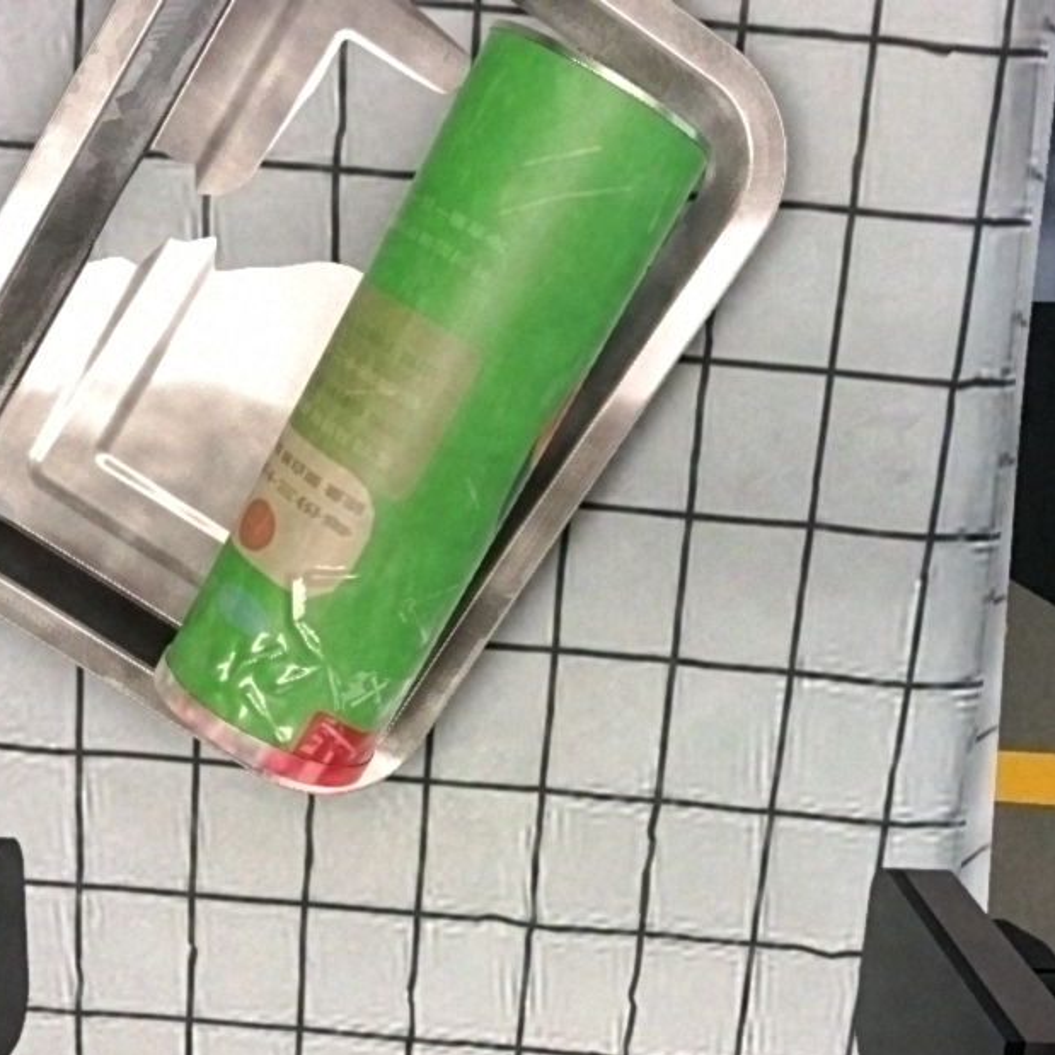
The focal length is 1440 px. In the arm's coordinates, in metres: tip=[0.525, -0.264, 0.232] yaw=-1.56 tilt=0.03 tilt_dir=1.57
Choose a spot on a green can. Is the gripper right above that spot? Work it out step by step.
Green can: at (493, 191)
Going straight down, the gripper lands at: (490, 527)
Offset right in the picture ≈ -0.003 m
Offset up in the picture ≈ 0.087 m
Picture right, in the arm's axes = (cos(yaw), sin(yaw)) = (cos(-1.56), sin(-1.56)) = (0.011, -1.000)
Picture up, in the arm's axes = (-sin(yaw), cos(yaw)) = (1.000, 0.011)
Move = offset right * picture right + offset up * picture up = -0.003 * (0.011, -1.000) + 0.087 * (1.000, 0.011) = (0.087, 0.004) m
Goal = tip + move = (0.525, -0.264) + (0.087, 0.004) = (0.612, -0.260) m
Length of the move = sqrt(0.087^2 + 0.004^2) = 0.087 m
Lined up (within 0.02 m)? 0.087 >= 0.02, so no
